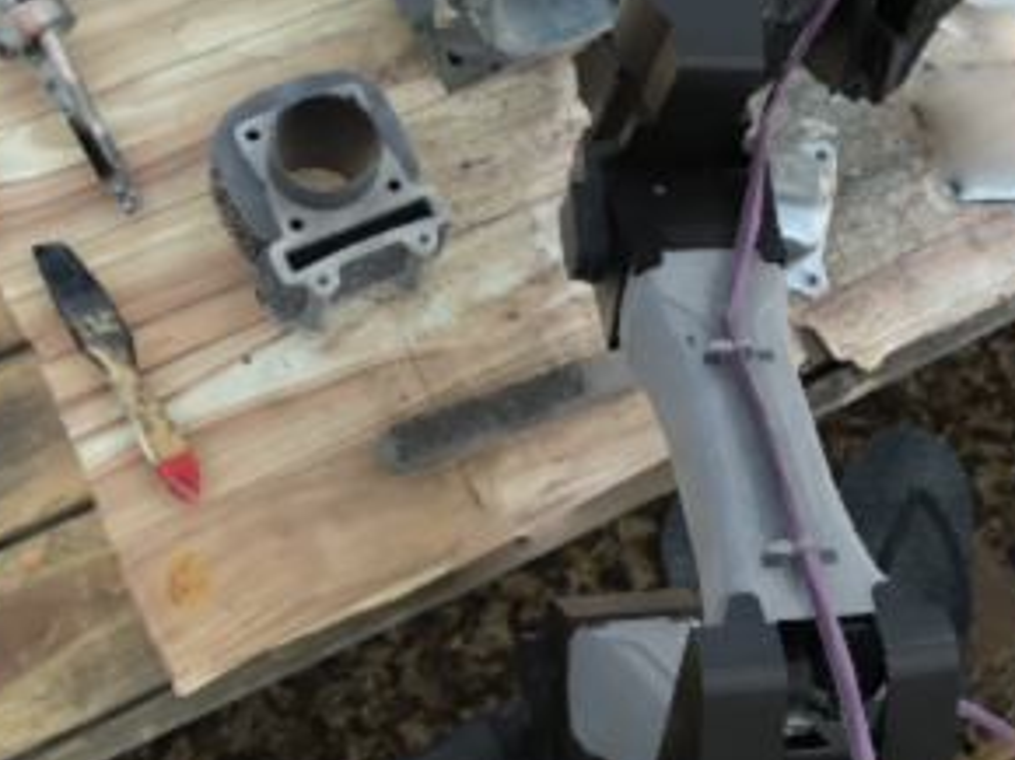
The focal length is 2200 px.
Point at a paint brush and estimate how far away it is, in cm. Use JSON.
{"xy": [82, 313], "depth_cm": 116.1}
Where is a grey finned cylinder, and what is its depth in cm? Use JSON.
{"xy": [292, 117], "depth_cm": 116.7}
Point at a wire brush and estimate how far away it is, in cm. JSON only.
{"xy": [404, 446], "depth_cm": 114.4}
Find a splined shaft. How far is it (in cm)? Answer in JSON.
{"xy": [40, 43], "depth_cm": 120.4}
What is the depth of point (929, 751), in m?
0.744
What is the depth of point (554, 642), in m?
1.014
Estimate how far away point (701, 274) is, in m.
0.867
